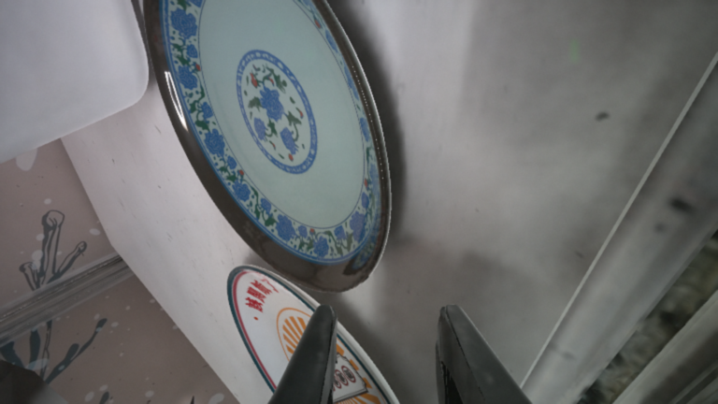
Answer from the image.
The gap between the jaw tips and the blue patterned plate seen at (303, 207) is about 101 millimetres.
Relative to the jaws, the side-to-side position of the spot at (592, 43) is 41 millimetres to the right.
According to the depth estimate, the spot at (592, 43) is 88 millimetres from the camera.
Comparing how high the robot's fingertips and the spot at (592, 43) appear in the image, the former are lower.
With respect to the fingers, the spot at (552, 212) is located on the right.
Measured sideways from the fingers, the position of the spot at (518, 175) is 36 millimetres to the right.
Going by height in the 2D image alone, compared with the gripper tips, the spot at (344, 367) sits lower.
